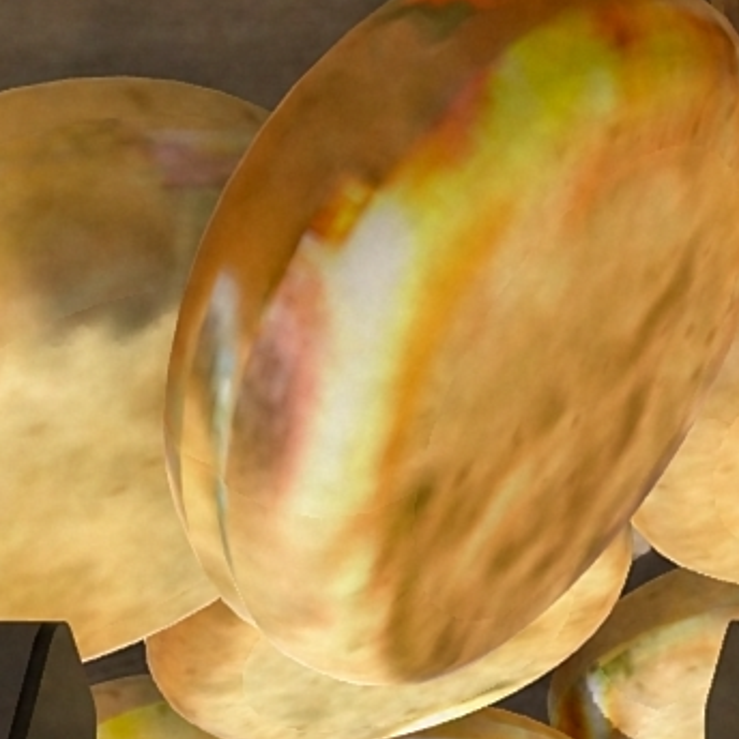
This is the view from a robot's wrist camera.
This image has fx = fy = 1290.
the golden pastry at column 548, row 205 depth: 0.13 metres.
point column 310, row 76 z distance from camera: 0.13 metres.
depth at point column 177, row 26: 0.15 metres.
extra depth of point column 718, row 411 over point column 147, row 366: 0.06 metres.
